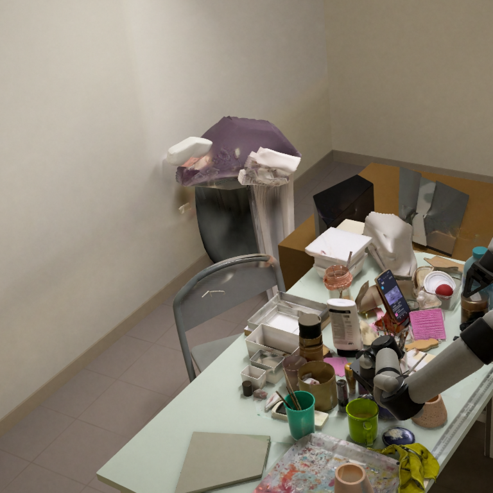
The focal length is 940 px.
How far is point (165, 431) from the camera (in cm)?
273.3
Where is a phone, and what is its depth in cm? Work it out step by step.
Position in the image: (393, 302)
Opposite edges: (381, 272), (404, 318)
Apparent size = √((404 - 381)² + (318 - 272)²) = 51 px
Actual size ≈ 16.6 cm
Distance = focal length · actual size / apparent size = 940 · 16.6 / 51 = 306.0 cm
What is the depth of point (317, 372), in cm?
277.0
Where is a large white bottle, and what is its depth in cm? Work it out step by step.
Position in the image: (338, 307)
Opposite edges: (331, 329), (359, 325)
Apparent size = √((359 - 331)² + (329 - 325)²) = 28 px
Actual size ≈ 8.6 cm
Distance = focal length · actual size / apparent size = 940 · 8.6 / 28 = 288.7 cm
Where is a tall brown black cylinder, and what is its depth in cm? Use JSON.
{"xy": [312, 333], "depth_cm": 275.6}
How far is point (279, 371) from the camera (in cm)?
284.0
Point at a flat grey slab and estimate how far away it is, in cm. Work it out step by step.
Position in the image: (220, 461)
Opposite edges: (184, 462), (264, 466)
Apparent size = √((264 - 184)² + (466 - 462)²) = 80 px
Actual size ≈ 22.3 cm
Distance = focal length · actual size / apparent size = 940 · 22.3 / 80 = 262.0 cm
